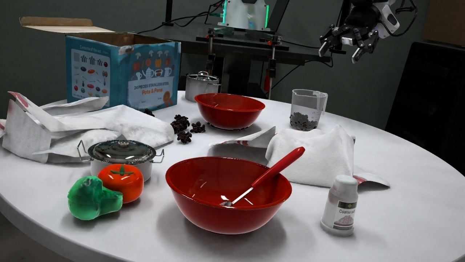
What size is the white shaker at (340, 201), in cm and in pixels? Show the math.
Physical span ~ 7.9 cm
Endpoints: (335, 234), (346, 175)
Span in the image = sqrt((346 - 335)**2 + (234 - 175)**2) = 60 px
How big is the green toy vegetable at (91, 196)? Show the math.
Physical span ~ 5.4 cm
Endpoints: (67, 204), (112, 190)
Span in the image = sqrt((112 - 67)**2 + (204 - 190)**2) = 47 px
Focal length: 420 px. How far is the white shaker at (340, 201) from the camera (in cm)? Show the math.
Depth = focal length * physical span / span in the image = 420 * 7.9 / 60 = 55.3 cm
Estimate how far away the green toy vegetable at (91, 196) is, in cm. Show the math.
Depth = focal length * physical span / span in the image = 420 * 5.4 / 47 = 48.3 cm
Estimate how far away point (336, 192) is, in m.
0.538
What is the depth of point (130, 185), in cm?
53.9
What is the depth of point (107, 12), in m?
2.416
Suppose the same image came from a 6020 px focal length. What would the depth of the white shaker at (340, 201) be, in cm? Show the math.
Depth = focal length * physical span / span in the image = 6020 * 7.9 / 60 = 792.6 cm
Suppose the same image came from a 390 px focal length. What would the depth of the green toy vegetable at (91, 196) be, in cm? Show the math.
Depth = focal length * physical span / span in the image = 390 * 5.4 / 47 = 44.8 cm
